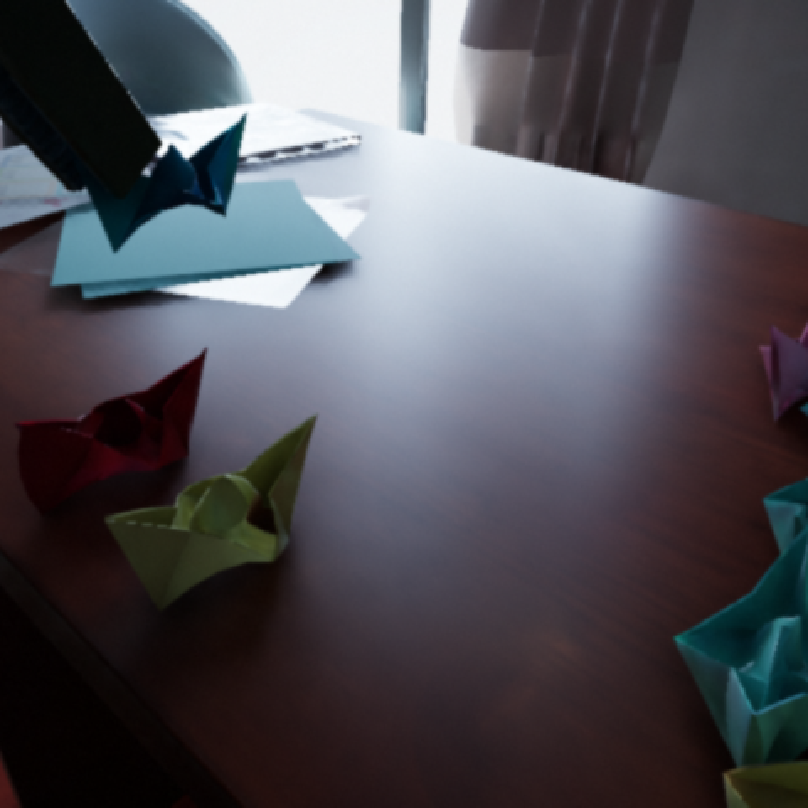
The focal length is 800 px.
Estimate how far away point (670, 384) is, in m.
0.34
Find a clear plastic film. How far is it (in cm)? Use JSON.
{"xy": [239, 290], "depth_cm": 41.7}
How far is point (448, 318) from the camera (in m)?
0.40
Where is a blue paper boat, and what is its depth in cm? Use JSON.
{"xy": [189, 177], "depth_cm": 28.0}
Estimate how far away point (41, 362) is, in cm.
36.0
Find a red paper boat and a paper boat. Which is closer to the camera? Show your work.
Red paper boat: pixel (143, 426), depth ≈ 28.7 cm
Paper boat: pixel (211, 539), depth ≈ 22.9 cm
Comparison: 22.9 < 28.7
Closer to the camera: paper boat
